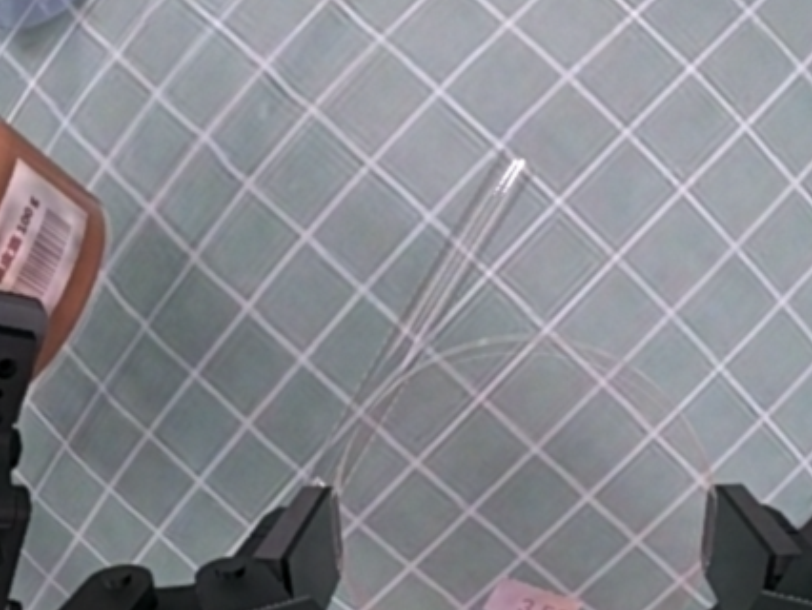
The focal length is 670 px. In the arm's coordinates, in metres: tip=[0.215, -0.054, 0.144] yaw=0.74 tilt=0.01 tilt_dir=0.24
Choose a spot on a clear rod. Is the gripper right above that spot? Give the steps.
Clear rod: at (382, 372)
Where the gripper would land: (506, 358)
Gap right in the image ≈ -0.058 m
Gap up in the image ≈ -0.003 m
Image right, in the arm's axes = (cos(yaw), sin(yaw)) = (cos(0.74), sin(0.74)) = (0.738, 0.674)
Image up, in the arm's axes = (-sin(yaw), cos(yaw)) = (-0.674, 0.738)
Move = gap right × image right + gap up × image up = -0.058 × (0.738, 0.674) + (-0.003) × (-0.674, 0.738) = (-0.041, -0.041) m
New position = tip + move = (0.215, -0.054) + (-0.041, -0.041) = (0.174, -0.095) m
Distance to move = √((-0.041)² + (-0.041)²) = 0.058 m
Lined up (within 0.02 m)? 0.058 ≥ 0.02, so no
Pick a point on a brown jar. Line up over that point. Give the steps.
Brown jar: at (20, 212)
Where the gripper would land: (506, 358)
Gap right in the image ≈ -0.129 m
Gap up in the image ≈ 0.075 m
Image right, in the arm's axes = (cos(yaw), sin(yaw)) = (cos(0.74), sin(0.74)) = (0.738, 0.674)
Image up, in the arm's axes = (-sin(yaw), cos(yaw)) = (-0.674, 0.738)
Move = gap right × image right + gap up × image up = -0.129 × (0.738, 0.674) + 0.075 × (-0.674, 0.738) = (-0.146, -0.032) m
New position = tip + move = (0.215, -0.054) + (-0.146, -0.032) = (0.069, -0.086) m
Distance to move = √((-0.146)² + (-0.032)²) = 0.149 m
Lined up already (within 0.02 m)? 0.149 ≥ 0.02, so no
